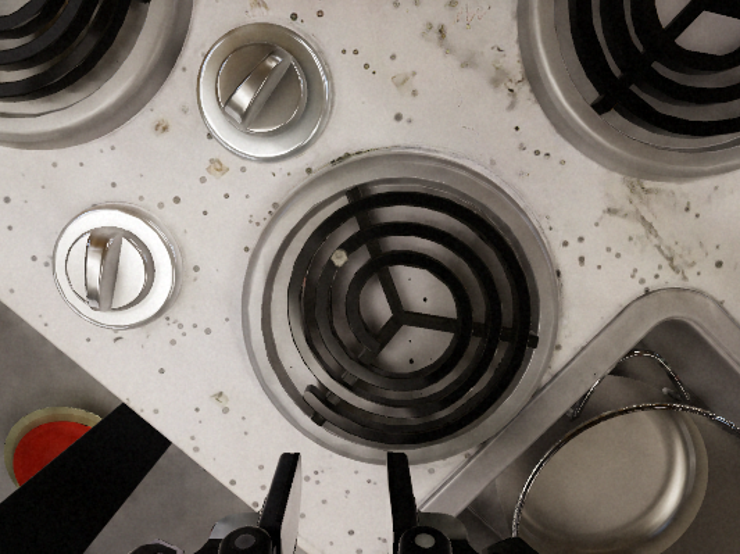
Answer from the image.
[INFO] required lateral move for the stove knob at x=246, y=92: left
[INFO] side offset from the fingertips to the point at x=439, y=418: right 3.8 centimetres
[INFO] the point at x=375, y=152 side-to-side offset from the gripper axis: right 1.1 centimetres
